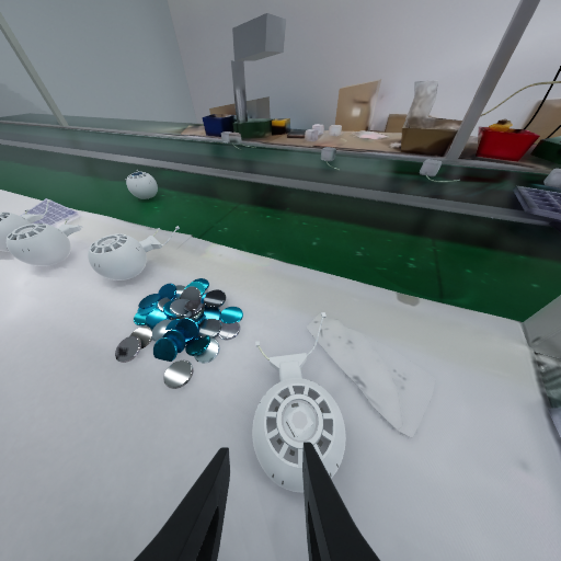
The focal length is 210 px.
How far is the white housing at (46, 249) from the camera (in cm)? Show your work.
Physical size: about 6.2 cm
Edges: (42, 223), (49, 265)
Size in the image = sqrt((49 - 42)^2 + (265 - 223)^2) = 43 px
Distance from the camera = focal length * physical size / size in the image = 210 * 6.2 / 43 = 30.3 cm
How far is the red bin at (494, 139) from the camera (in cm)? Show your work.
Physical size: about 11.8 cm
Edges: (505, 159), (510, 120)
Size in the image = sqrt((510 - 505)^2 + (159 - 120)^2) = 39 px
Distance from the camera = focal length * physical size / size in the image = 210 * 11.8 / 39 = 63.5 cm
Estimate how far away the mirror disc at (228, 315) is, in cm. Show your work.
Physical size: about 2.7 cm
Edges: (220, 315), (242, 315)
Size in the image = 242 - 220 = 22 px
Distance from the camera = focal length * physical size / size in the image = 210 * 2.7 / 22 = 25.8 cm
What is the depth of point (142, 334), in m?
0.238
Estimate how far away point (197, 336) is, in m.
0.234
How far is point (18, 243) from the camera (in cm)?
29.1
